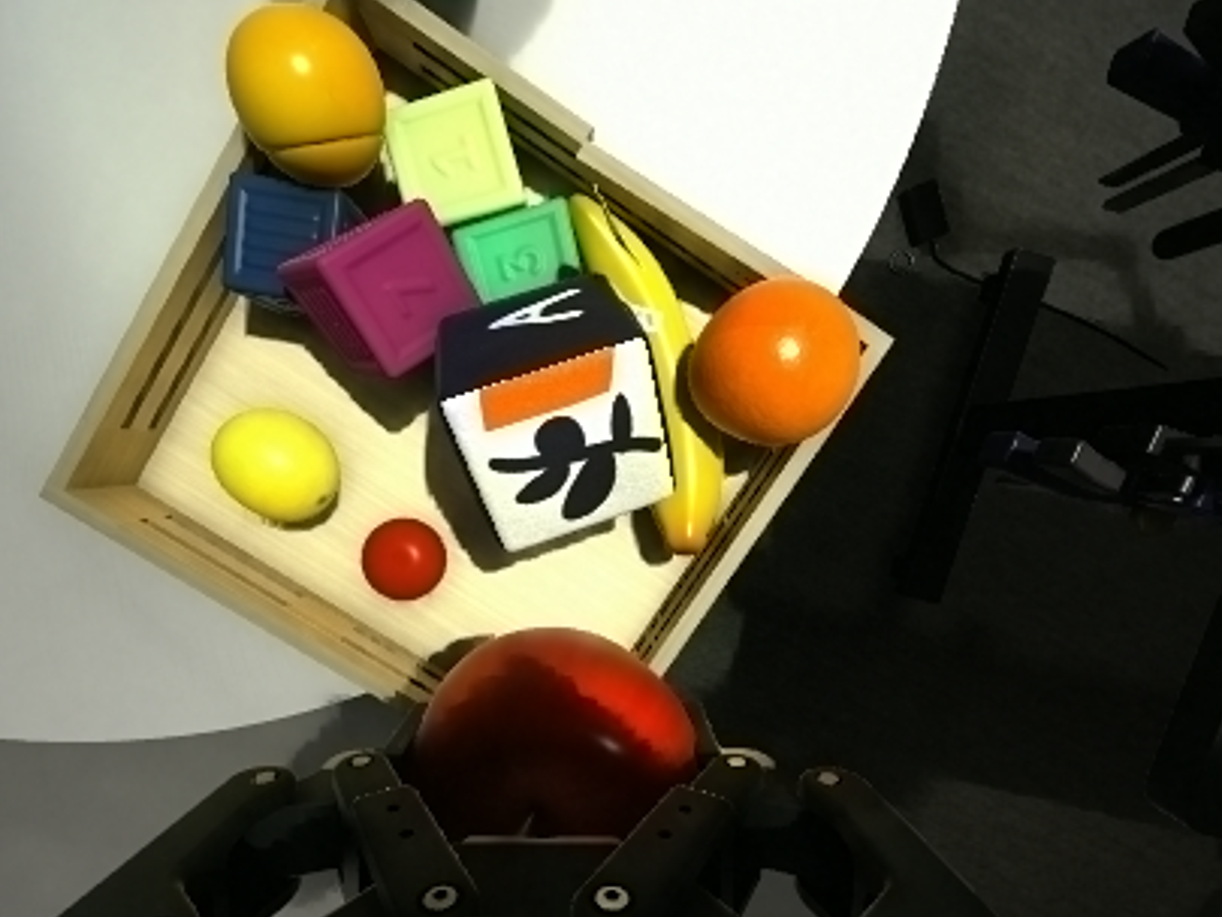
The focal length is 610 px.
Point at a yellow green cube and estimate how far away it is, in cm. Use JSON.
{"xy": [435, 152], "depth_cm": 26.6}
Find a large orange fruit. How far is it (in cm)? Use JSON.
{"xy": [761, 345], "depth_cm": 23.9}
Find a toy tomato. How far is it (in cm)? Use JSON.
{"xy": [417, 547], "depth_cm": 31.1}
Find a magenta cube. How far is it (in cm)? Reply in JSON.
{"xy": [390, 324], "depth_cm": 24.6}
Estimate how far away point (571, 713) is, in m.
0.14
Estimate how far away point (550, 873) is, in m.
0.10
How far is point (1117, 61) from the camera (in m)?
0.35
